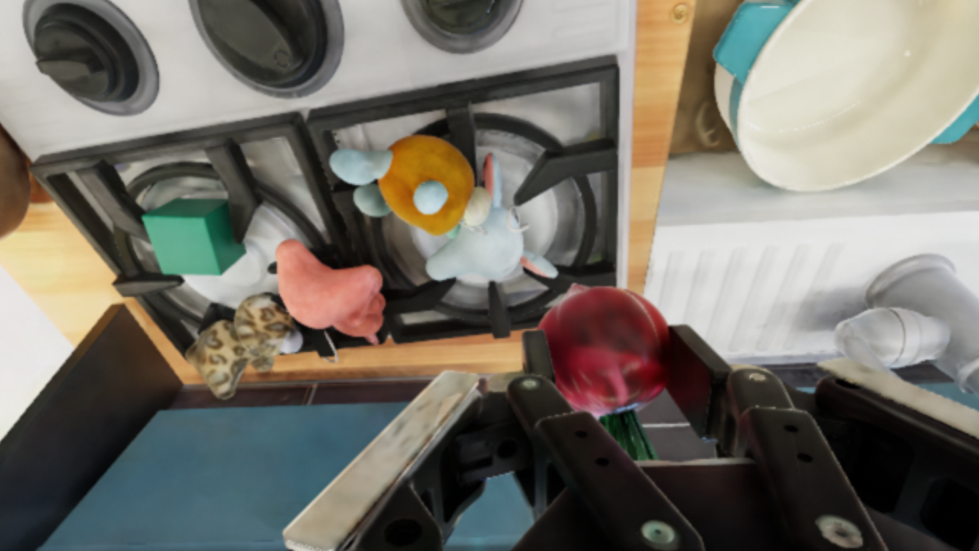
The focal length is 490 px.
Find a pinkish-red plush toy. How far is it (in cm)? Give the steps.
Location: (331, 294)
Edges: (277, 274), (382, 310)
Size in pixels = √((382 − 277)² + (310 − 274)²) = 111 px
True size ≈ 5.2 cm
Depth = focal length × true size / size in pixels = 490 × 5.2 / 111 = 23.0 cm
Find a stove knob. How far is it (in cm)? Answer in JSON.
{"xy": [242, 5], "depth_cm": 18.1}
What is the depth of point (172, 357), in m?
0.360
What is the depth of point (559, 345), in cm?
16.0
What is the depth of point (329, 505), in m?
0.080
